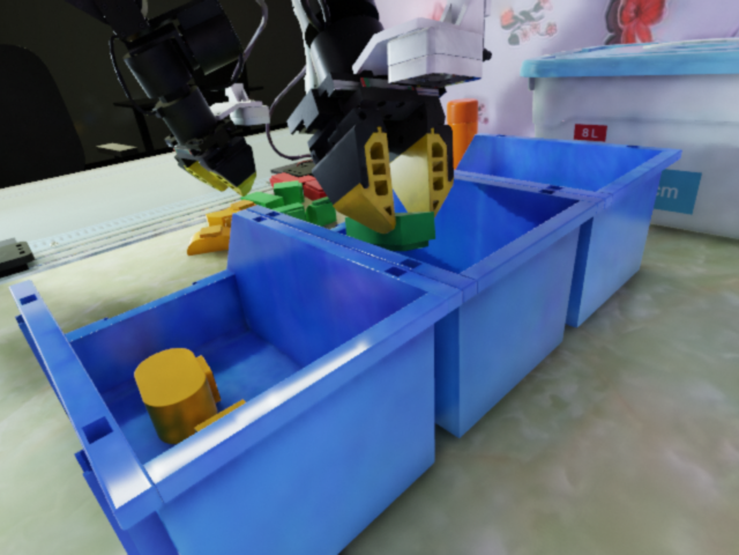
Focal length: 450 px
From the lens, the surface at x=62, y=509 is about 0.254m away.
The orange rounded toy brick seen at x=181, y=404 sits 0.275m from the camera.
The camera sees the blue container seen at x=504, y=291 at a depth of 0.255m.
